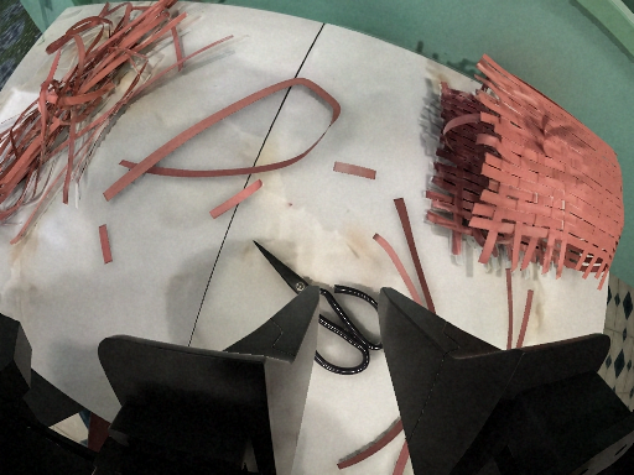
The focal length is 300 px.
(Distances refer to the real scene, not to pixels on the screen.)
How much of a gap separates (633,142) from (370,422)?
2.456ft

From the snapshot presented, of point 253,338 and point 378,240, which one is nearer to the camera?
point 253,338

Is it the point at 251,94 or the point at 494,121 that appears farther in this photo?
the point at 251,94

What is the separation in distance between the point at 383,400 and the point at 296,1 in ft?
2.047

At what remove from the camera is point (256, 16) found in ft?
1.181

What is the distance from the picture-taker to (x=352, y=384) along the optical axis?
272 mm

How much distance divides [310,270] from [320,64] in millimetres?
267

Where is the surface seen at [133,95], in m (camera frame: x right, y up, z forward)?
(-0.234, 0.180, 0.297)

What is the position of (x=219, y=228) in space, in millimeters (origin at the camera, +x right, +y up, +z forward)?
(-99, 9, 290)

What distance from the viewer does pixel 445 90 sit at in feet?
1.158

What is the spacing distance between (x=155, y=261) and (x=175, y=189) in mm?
80

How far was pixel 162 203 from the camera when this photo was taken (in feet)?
0.947

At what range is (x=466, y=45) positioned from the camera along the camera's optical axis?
0.396m

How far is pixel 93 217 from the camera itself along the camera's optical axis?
0.904 ft

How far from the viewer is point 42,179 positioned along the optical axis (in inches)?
10.82

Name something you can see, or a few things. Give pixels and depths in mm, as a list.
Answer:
- black scissors [358, 342]: 272 mm
- dark reddish strip [410, 238]: 303 mm
- long pinkish-red strip [113, 191]: 271 mm

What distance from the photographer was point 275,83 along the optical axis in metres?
0.334

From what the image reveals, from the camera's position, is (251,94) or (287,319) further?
(251,94)
